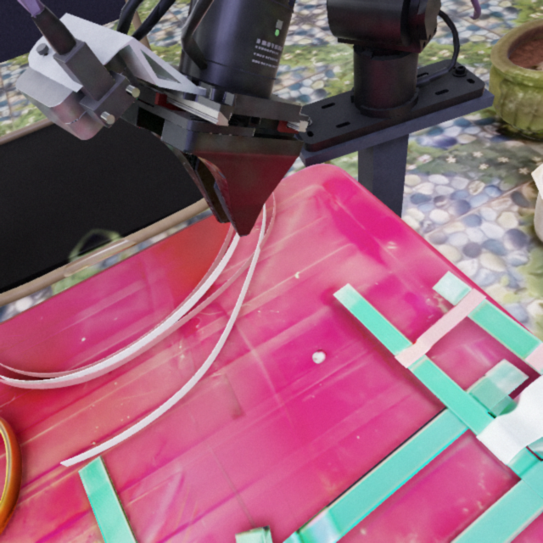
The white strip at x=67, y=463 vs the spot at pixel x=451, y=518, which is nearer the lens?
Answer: The spot at pixel x=451, y=518.
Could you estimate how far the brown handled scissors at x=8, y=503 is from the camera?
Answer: 11.5 inches.
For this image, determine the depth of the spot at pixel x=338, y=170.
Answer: 17.4 inches.
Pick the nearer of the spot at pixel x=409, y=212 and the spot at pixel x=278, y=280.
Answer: The spot at pixel x=278, y=280.
